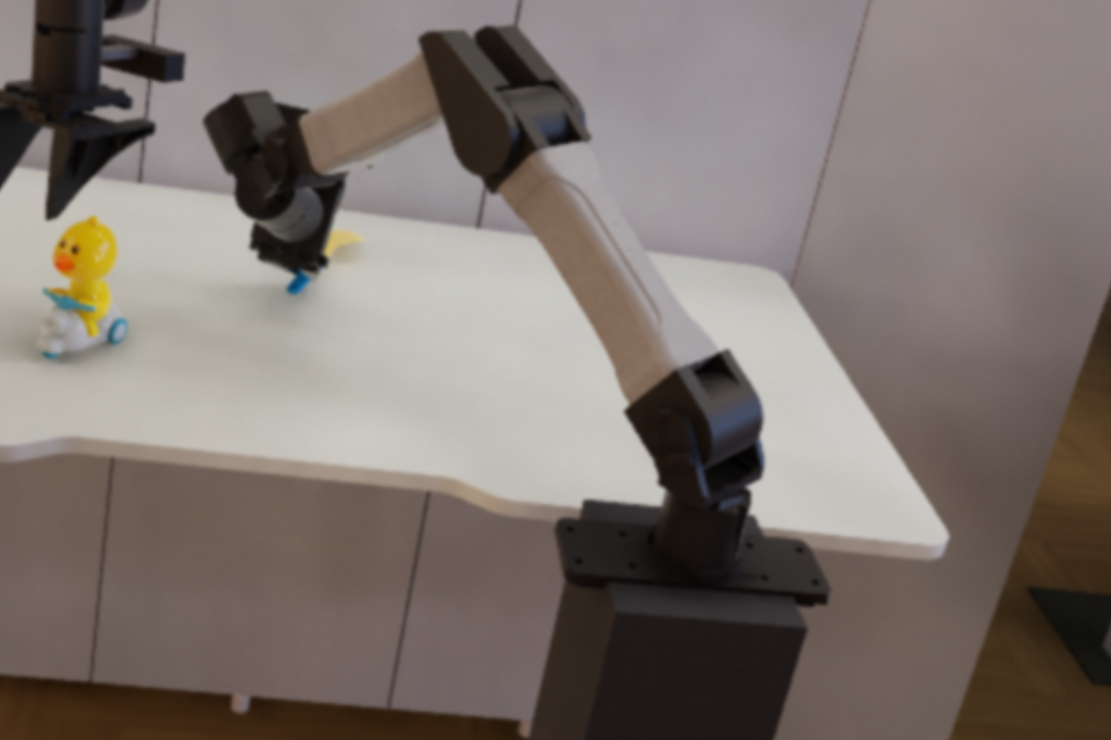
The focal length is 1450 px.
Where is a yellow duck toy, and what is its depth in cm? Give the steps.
Position in the image: (84, 263)
Opposite edges: (69, 227), (83, 349)
Apparent size = √((83 - 69)² + (349 - 227)²) = 123 px
True size ≈ 11.0 cm
Distance = focal length · true size / apparent size = 1450 · 11.0 / 123 = 129.7 cm
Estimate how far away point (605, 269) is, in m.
1.059
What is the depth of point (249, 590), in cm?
191.9
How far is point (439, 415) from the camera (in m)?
1.309
